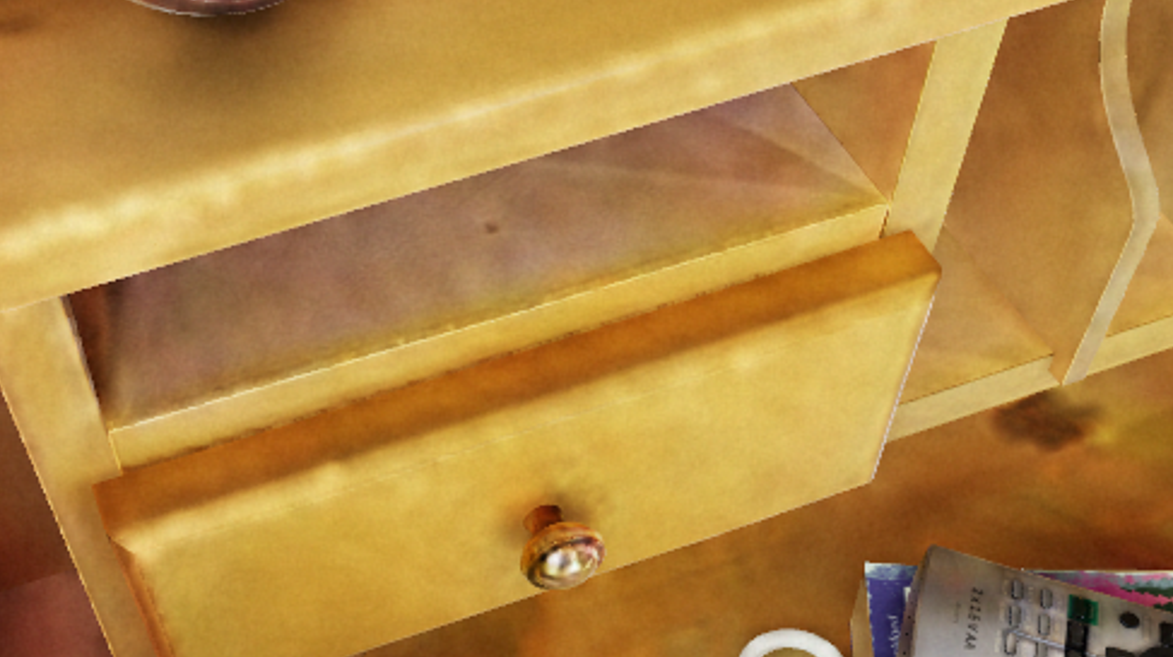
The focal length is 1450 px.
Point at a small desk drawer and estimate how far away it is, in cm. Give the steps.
Position in the image: (526, 470)
Edge pixels: (134, 599), (914, 355)
Span in the image = √((914 - 134)² + (599 - 355)²) = 817 px
Real span ≈ 20.2 cm
Distance = focal length · real span / span in the image = 1450 · 20.2 / 817 = 35.9 cm
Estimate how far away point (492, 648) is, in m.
0.570
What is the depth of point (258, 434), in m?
0.335
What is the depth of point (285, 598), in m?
0.356
